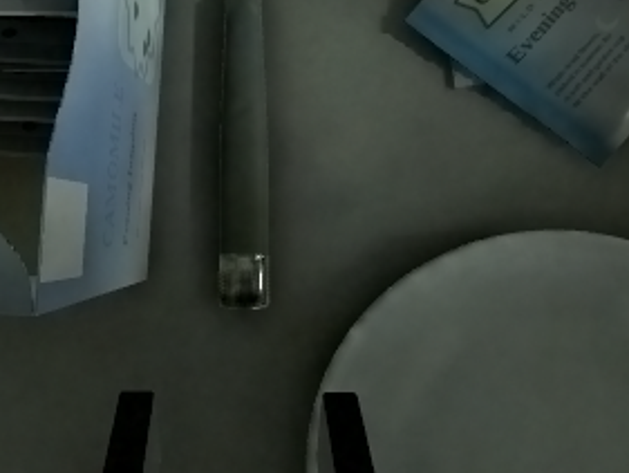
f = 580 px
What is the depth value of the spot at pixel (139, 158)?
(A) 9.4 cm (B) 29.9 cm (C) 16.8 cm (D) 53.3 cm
(C)
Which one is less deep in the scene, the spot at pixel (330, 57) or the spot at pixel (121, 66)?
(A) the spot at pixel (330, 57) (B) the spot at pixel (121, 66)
(B)
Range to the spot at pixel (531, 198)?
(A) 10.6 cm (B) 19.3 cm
(B)
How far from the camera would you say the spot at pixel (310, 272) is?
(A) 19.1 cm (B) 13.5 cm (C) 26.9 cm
(A)
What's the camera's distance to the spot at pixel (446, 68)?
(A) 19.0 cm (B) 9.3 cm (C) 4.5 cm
(A)
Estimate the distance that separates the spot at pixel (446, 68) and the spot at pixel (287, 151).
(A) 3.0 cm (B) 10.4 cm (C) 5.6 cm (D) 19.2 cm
(C)
